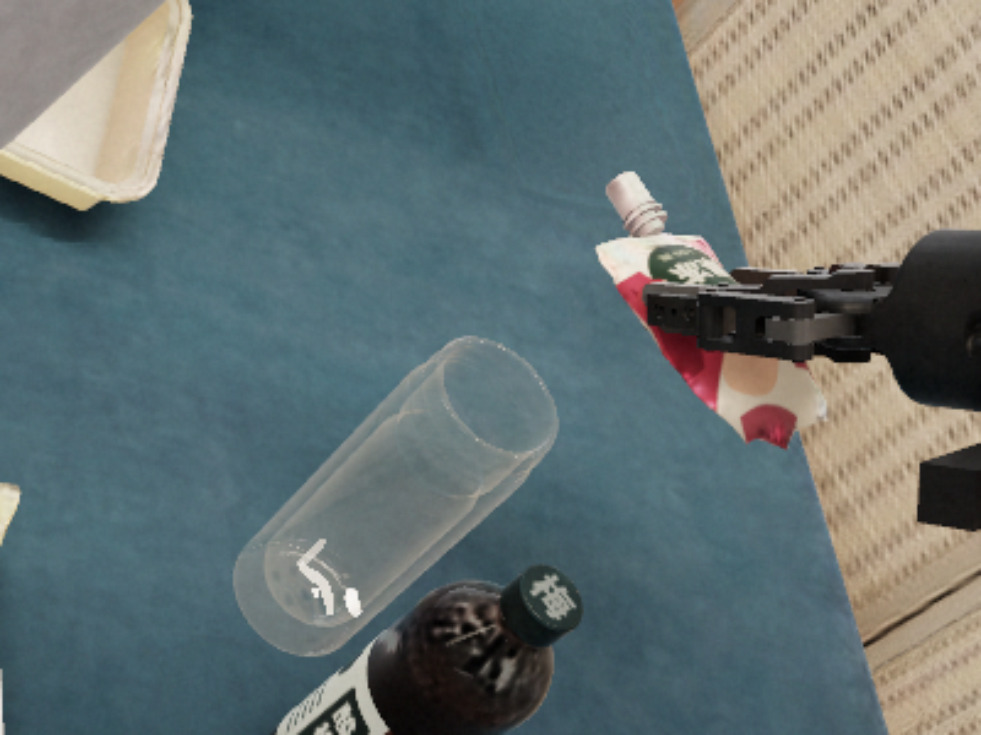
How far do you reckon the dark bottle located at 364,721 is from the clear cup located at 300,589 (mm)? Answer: 96 millimetres
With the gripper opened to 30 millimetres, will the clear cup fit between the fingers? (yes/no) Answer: no
